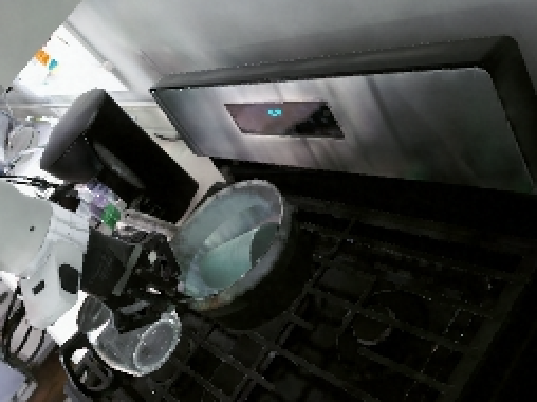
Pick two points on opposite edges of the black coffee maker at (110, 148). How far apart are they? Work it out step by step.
Real size ≈ 34.8 cm
Endpoints: (57, 122), (196, 191)
Size in pixels = √((196 - 57)² + (191 - 122)²) = 155 px
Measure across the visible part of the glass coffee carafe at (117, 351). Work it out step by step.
Real size ≈ 20.6 cm
Endpoints: (70, 376), (179, 319)
Size in pixels = √((179 - 70)² + (376 - 319)²) = 123 px
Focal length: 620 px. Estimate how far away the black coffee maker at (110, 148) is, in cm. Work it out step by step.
Depth = focal length · real size / size in pixels = 620 · 34.8 / 155 = 139.2 cm
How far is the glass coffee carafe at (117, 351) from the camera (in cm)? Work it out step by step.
Depth = focal length · real size / size in pixels = 620 · 20.6 / 123 = 103.8 cm
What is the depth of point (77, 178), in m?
1.332
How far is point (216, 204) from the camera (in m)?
0.868
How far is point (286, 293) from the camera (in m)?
0.749
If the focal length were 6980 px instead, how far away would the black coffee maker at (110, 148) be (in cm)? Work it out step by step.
Depth = focal length · real size / size in pixels = 6980 · 34.8 / 155 = 1567.1 cm
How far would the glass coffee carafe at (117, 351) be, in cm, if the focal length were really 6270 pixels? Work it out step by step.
Depth = focal length · real size / size in pixels = 6270 · 20.6 / 123 = 1050.1 cm
